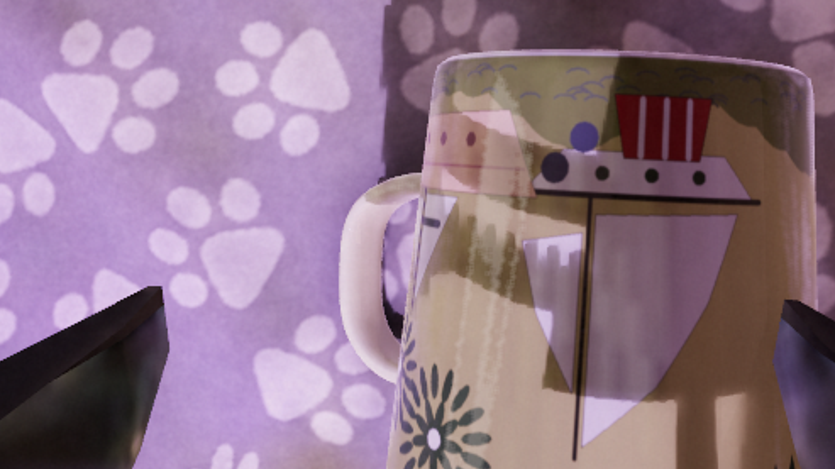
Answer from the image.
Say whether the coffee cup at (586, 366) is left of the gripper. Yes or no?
no
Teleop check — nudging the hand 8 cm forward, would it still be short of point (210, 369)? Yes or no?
yes
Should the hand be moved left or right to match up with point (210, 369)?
left
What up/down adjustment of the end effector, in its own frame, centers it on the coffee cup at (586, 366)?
down 2.1 cm
